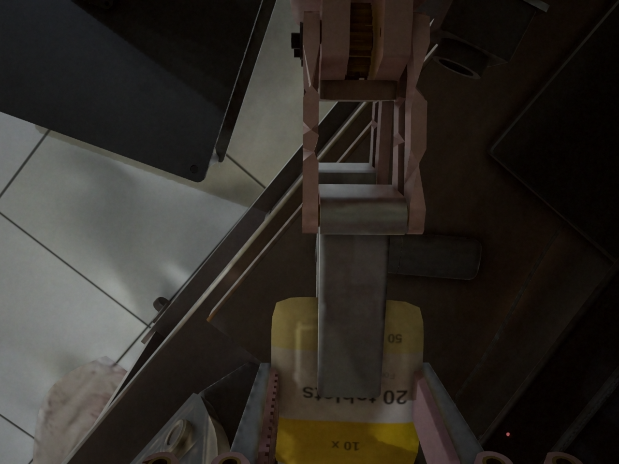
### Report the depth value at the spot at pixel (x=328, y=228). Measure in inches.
5.2 inches

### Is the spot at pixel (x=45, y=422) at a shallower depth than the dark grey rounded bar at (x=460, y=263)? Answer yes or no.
No

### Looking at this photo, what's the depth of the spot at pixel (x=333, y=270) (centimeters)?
15.6 centimeters

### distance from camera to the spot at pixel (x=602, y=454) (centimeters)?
33.1 centimeters

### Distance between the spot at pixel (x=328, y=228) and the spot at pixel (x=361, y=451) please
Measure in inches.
4.4 inches

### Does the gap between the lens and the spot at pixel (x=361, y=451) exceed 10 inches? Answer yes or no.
No

